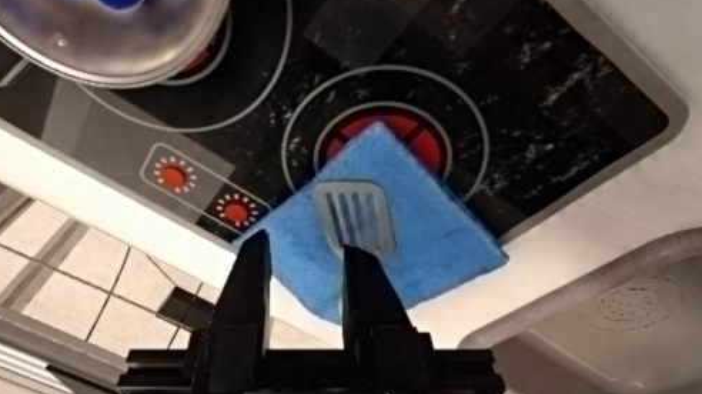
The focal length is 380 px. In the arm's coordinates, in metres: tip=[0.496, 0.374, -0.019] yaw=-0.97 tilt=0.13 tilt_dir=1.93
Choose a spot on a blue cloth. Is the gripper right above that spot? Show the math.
Blue cloth: pixel (453, 233)
Where the gripper would land: (320, 176)
Error right in the picture: about 0.066 m
Error up in the picture: about -0.028 m
Picture right, in the arm's axes = (cos(yaw), sin(yaw)) = (cos(-0.97), sin(-0.97)) = (0.565, -0.825)
Picture up, in the arm's axes = (-sin(yaw), cos(yaw)) = (0.825, 0.565)
Move = error right * picture right + error up * picture up = 0.066 * (0.565, -0.825) + (-0.028) * (0.825, 0.565) = (0.014, -0.070) m
Target = tip + move = (0.496, 0.374) + (0.014, -0.070) = (0.510, 0.304) m
Distance to move = sqrt(0.014^2 + (-0.070)^2) = 0.071 m
Lined up (within 0.02 m)? 0.071 >= 0.02, so no
